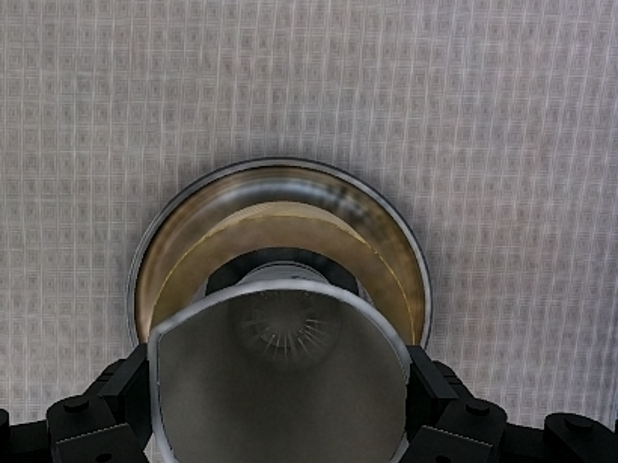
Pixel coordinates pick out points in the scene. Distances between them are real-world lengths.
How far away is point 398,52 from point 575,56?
79mm

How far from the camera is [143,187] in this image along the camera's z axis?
0.217 m

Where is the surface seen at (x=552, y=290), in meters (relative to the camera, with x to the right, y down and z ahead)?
(0.116, 0.028, 0.234)

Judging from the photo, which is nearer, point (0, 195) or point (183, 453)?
point (183, 453)

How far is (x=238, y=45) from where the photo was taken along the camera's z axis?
21.1 centimetres

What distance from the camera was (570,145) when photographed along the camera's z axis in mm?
225

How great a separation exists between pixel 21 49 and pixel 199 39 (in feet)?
0.260

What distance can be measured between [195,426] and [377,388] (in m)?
0.060

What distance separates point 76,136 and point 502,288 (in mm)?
212

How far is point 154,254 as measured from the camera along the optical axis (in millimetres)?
212

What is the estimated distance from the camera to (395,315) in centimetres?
17.3

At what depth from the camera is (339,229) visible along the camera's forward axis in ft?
0.551

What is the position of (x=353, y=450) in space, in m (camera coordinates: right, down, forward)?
(0.014, 0.070, 0.152)

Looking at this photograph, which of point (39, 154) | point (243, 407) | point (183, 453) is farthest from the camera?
point (39, 154)

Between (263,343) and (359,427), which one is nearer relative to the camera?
(359,427)

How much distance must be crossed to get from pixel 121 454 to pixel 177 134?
0.162 meters

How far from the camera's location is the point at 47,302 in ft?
0.729

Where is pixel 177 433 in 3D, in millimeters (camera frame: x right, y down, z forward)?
(-39, 60, 139)

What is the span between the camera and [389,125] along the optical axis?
0.719 feet

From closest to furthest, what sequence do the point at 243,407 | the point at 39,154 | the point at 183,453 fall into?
1. the point at 183,453
2. the point at 243,407
3. the point at 39,154

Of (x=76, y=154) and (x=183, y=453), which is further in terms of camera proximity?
(x=76, y=154)

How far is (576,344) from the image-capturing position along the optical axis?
239 mm

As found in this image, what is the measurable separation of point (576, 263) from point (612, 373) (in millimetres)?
60
